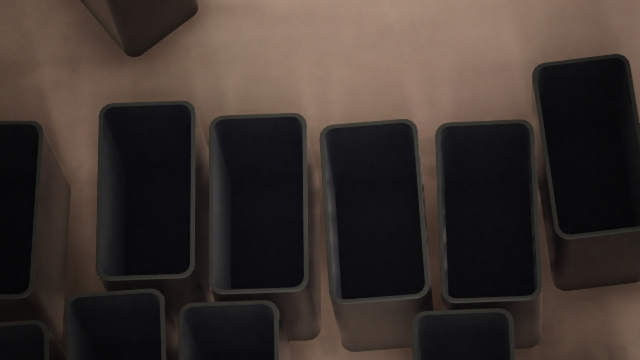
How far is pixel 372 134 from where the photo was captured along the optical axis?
743mm

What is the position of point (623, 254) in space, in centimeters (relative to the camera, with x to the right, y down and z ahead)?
(8.8, 2.2, 73.8)

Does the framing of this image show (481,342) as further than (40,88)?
No

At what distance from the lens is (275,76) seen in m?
0.798

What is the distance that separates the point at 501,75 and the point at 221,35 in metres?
0.090

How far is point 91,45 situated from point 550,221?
16.5 cm

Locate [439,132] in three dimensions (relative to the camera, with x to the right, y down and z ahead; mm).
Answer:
(35, -14, 733)

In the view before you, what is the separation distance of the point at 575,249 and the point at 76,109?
0.171m

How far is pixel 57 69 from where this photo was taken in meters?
0.805

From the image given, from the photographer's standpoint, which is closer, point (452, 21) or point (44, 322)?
point (44, 322)

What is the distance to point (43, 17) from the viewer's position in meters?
0.811

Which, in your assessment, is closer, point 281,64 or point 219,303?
point 219,303

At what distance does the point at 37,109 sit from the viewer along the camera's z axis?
2.626 ft

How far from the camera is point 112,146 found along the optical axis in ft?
2.493

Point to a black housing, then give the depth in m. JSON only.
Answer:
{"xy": [469, 192], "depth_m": 0.777}

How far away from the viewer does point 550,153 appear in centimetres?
77.9

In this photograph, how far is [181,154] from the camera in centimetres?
78.1

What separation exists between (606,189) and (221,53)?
129mm
